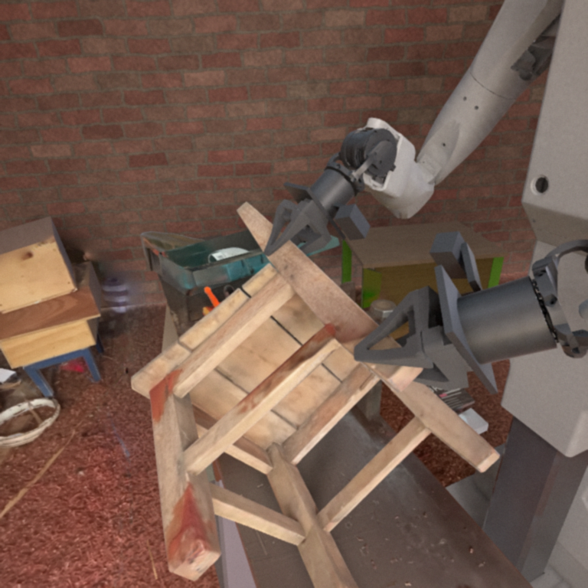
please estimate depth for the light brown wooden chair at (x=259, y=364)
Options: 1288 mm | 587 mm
587 mm
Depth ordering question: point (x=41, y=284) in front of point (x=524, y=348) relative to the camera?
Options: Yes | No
No
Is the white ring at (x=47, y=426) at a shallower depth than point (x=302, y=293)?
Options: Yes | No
No
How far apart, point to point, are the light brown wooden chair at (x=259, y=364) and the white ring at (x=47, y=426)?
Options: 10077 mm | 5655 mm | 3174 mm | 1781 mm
1781 mm
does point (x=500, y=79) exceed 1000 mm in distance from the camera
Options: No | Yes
No
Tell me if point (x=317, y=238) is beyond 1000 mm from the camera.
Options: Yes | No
No
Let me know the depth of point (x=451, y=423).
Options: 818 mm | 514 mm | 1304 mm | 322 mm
514 mm
